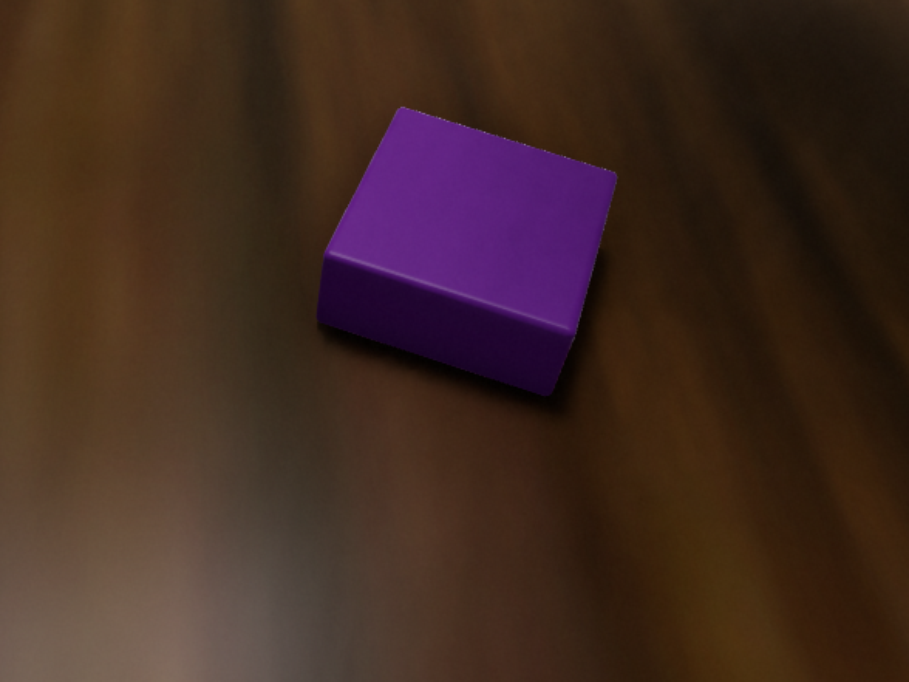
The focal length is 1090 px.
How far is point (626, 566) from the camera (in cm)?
10.7
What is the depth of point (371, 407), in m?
0.115
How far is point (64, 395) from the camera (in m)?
0.110
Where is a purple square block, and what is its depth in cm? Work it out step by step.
Location: (407, 269)
Edges: (346, 208), (588, 287)
Size in pixels = sqrt((588 - 346)**2 + (287 - 208)**2) = 255 px
Physical size ~ 2.7 cm
Distance from the camera = focal length * physical size / size in pixels = 1090 * 2.7 / 255 = 11.5 cm
